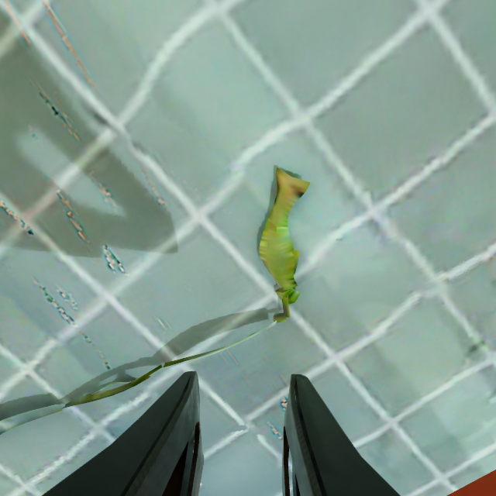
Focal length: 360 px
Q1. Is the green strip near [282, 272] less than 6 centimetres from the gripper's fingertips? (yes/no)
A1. yes

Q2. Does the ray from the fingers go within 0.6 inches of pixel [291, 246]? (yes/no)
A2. no

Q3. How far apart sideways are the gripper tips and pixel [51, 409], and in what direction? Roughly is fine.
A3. left: 3 inches

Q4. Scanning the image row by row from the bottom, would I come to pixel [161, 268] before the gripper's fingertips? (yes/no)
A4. no

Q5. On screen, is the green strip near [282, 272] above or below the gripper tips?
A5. above

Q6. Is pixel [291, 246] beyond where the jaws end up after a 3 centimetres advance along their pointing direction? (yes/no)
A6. yes

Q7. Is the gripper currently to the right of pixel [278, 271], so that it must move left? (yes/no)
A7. no

